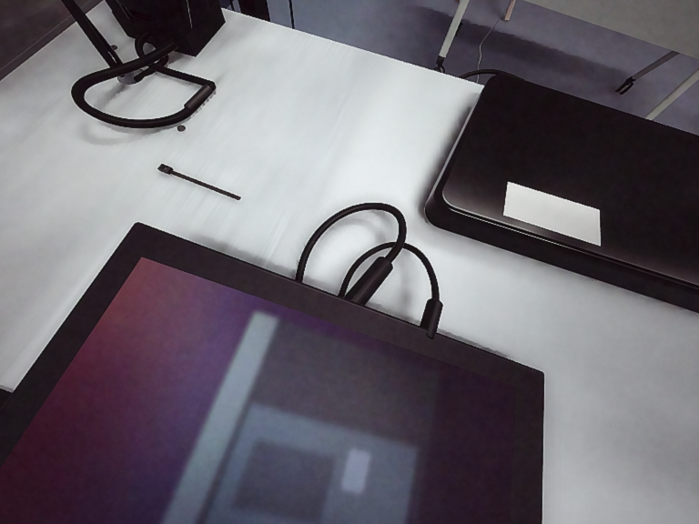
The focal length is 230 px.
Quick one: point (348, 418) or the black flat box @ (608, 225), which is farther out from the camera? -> The black flat box @ (608, 225).
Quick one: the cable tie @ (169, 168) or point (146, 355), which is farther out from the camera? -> The cable tie @ (169, 168).
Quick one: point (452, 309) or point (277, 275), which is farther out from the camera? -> Point (452, 309).
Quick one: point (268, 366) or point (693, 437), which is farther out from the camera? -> Point (693, 437).
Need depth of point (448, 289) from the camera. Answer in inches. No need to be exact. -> 5 in.
